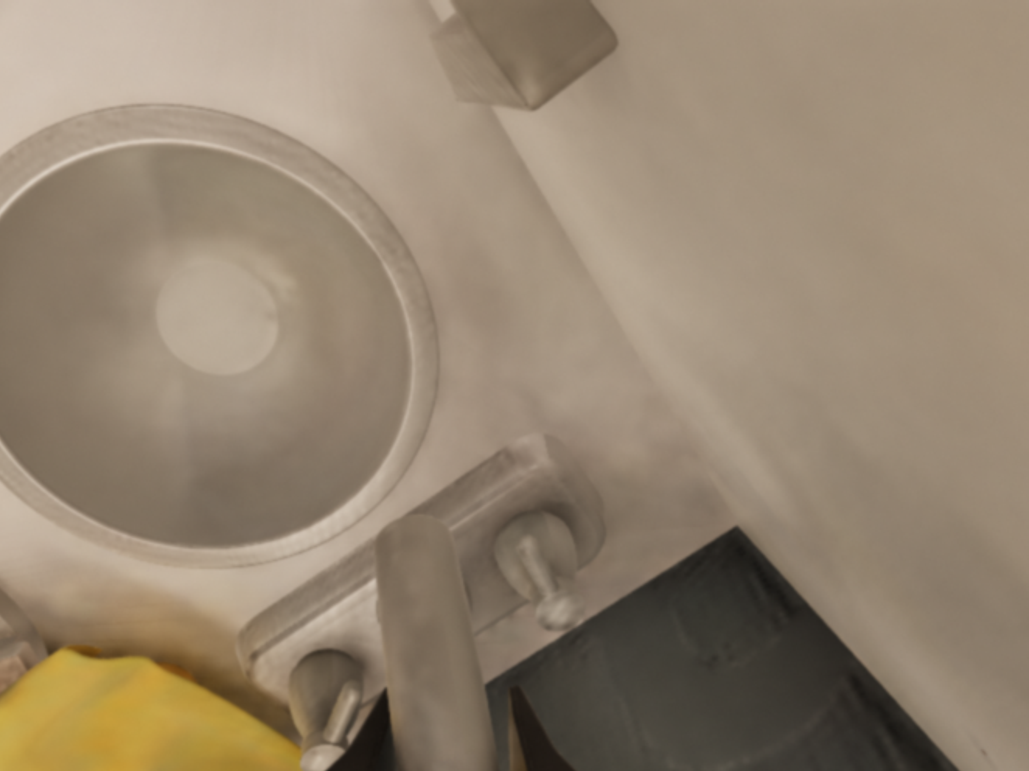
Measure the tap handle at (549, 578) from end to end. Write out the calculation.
True span ~ 4.6 cm
Edge pixels: (517, 514), (573, 626)
Apparent span = sqrt((573 - 517)**2 + (626 - 514)**2) = 125 px
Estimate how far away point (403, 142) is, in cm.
22.3
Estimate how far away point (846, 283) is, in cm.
8.2
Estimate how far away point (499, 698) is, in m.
0.320
